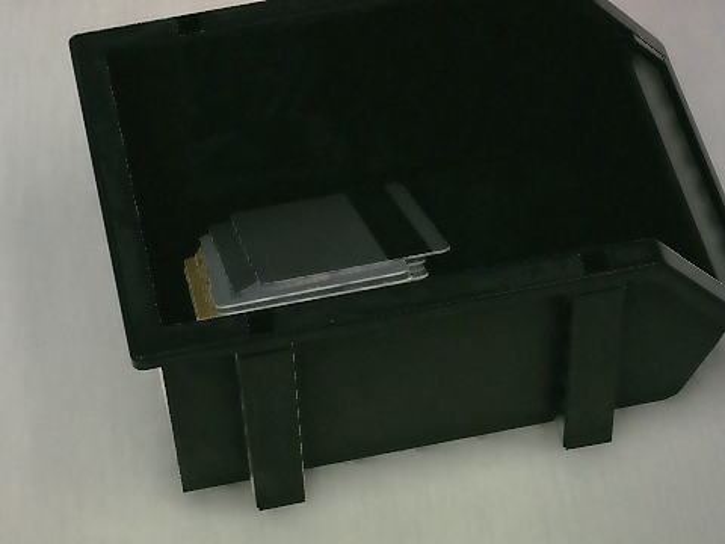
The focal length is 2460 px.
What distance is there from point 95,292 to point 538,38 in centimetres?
15.4

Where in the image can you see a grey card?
(292, 247)

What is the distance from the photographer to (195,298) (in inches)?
27.43

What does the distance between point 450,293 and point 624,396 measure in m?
0.090

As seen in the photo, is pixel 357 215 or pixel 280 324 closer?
pixel 280 324

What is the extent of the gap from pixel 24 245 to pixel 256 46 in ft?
0.345

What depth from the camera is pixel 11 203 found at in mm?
768

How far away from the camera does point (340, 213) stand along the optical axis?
73.6cm

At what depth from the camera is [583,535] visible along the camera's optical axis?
684 millimetres

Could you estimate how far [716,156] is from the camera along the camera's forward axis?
77.0 centimetres

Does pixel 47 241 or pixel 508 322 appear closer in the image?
pixel 508 322

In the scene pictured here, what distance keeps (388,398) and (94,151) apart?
0.106m

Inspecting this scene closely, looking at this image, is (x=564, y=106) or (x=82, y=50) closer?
(x=82, y=50)

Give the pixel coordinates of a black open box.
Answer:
(550, 263)

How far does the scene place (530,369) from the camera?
26.87 inches

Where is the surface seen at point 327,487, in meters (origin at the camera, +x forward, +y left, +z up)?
(0.697, 0.010, -0.061)

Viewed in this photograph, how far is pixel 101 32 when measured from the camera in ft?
2.301

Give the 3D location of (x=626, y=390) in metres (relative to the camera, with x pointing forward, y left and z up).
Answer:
(0.702, -0.075, -0.034)

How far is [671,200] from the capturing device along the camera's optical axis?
707 millimetres
